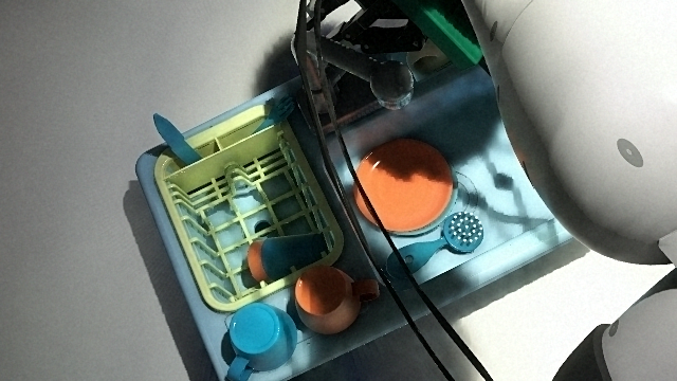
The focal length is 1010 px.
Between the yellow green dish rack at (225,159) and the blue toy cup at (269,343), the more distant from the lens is the yellow green dish rack.
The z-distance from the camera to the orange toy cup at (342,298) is 0.867 m.
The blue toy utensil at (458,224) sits 0.956 m from the camera.
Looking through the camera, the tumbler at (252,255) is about 0.959 m away.
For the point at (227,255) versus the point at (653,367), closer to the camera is the point at (653,367).
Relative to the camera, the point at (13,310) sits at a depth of 1.071 m.
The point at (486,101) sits 1.022 m from the camera.
